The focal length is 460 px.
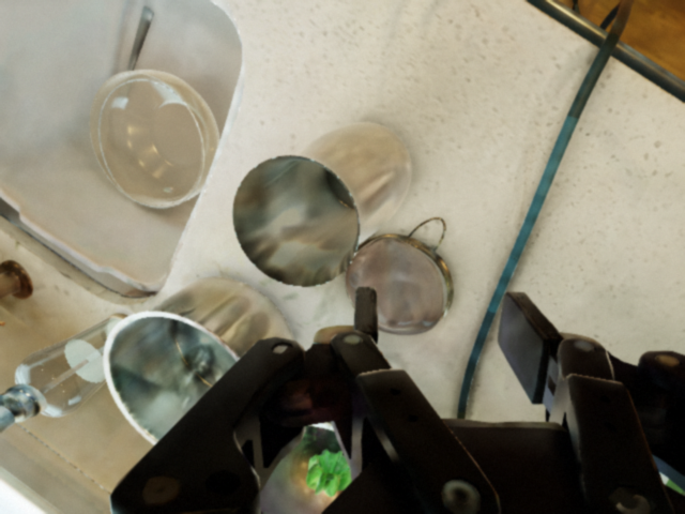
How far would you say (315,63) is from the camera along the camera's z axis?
0.39 meters

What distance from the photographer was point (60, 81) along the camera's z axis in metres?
0.63

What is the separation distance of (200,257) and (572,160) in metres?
0.37

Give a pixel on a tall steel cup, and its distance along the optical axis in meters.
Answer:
[352,179], 0.274 meters

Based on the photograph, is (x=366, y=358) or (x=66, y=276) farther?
(x=66, y=276)

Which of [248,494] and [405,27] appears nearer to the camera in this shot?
[248,494]

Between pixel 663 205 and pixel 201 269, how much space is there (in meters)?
0.43

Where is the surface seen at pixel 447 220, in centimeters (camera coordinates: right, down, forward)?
(9.2, -3.2, 40.1)

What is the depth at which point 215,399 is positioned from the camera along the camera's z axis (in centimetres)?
9.8

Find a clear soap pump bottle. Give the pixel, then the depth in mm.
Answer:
[75,363], 477 mm

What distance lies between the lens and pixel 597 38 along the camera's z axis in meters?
0.38

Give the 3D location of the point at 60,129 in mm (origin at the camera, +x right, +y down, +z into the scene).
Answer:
(-416, -189, 680)

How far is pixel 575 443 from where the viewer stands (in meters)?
0.09

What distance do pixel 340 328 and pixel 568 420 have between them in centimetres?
6.7

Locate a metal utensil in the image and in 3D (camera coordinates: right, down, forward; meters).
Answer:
[143,21], at (-0.282, -0.334, 0.655)

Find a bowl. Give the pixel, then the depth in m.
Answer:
[131,111], 0.696 m

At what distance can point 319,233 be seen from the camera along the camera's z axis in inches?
14.06

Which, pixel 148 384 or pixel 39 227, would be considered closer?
pixel 148 384

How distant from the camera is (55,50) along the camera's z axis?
599mm

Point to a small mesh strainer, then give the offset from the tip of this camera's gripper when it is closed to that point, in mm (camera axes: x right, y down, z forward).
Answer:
[416,312], offset (28, 27, 218)

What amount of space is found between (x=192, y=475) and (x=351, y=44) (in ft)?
1.19

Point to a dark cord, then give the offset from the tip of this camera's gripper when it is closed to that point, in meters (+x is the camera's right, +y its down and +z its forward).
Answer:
[543, 190], offset (0.115, -0.069, 0.174)

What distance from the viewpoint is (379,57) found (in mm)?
370
